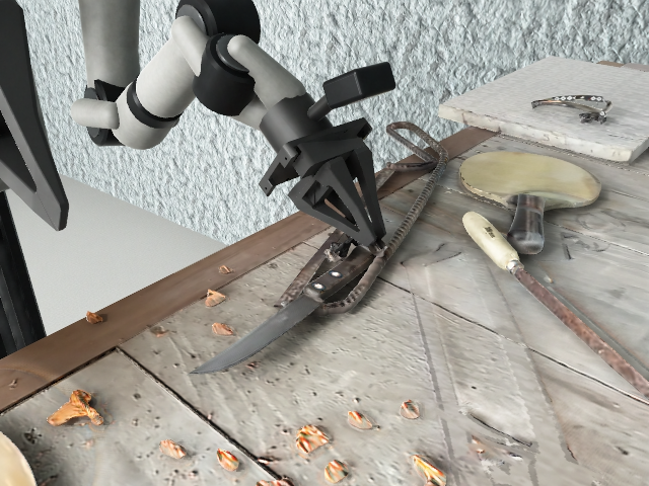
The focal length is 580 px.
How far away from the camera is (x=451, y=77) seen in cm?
149.2

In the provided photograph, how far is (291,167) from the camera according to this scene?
20.18 inches

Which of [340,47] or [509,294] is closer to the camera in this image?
[509,294]

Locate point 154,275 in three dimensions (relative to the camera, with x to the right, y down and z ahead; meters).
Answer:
(-0.624, 0.121, 2.128)

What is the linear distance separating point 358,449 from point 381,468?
18 mm

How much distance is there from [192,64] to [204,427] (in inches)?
12.44

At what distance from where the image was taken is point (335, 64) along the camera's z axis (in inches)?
66.16

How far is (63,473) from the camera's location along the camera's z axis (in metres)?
0.328

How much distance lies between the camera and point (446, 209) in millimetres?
617

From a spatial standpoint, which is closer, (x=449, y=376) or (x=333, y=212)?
(x=449, y=376)

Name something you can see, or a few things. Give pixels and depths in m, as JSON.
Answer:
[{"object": "small orange scrap", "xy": [80, 404], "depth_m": 0.365}, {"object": "table tennis paddle", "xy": [510, 184], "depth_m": 0.645}, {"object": "long thin metal rod", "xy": [380, 178], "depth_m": 0.665}, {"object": "kitchen knife", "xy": [321, 292], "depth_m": 0.456}, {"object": "file", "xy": [494, 244], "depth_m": 0.520}]

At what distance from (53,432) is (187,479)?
0.093 metres

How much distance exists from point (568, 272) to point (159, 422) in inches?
14.40

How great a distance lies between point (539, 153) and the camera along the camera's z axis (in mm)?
761

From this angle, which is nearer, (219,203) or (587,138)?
(587,138)

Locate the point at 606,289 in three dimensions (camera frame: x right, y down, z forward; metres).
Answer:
(0.242, 0.040, 0.496)

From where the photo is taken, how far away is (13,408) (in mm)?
368

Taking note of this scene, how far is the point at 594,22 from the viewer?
1.253 meters
